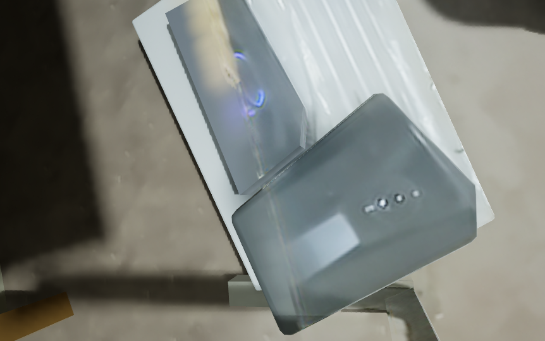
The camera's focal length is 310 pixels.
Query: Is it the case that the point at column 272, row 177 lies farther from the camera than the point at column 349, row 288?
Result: yes
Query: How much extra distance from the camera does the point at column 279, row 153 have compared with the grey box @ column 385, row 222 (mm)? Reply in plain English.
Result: The gap is 75 mm.
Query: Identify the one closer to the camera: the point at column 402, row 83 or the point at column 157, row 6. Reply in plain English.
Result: Closer: the point at column 402, row 83
